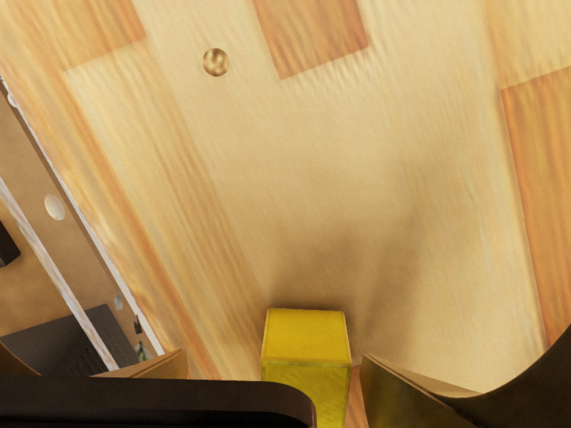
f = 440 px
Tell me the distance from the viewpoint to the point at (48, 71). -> 13.4 centimeters.
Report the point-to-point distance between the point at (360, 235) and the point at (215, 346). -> 7.1 centimeters.
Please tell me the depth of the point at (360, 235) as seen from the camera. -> 15.0 centimeters.
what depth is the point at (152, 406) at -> 3.7 centimeters.
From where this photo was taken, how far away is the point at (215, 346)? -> 16.9 centimeters.
